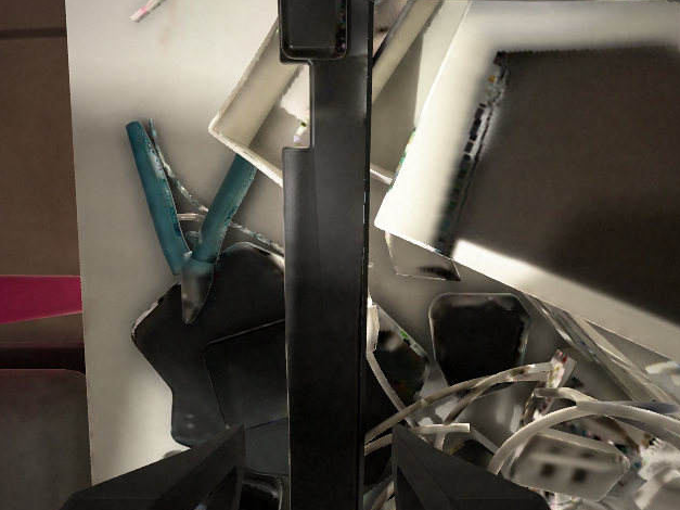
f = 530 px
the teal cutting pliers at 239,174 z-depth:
0.242 meters
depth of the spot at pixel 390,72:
0.184 meters
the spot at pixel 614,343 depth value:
0.163 meters
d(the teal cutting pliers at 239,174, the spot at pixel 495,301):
0.129 meters
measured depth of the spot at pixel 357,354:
0.161 meters
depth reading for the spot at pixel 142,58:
0.254 meters
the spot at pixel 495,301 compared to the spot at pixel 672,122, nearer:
the spot at pixel 672,122
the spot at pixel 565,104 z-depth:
0.146 meters
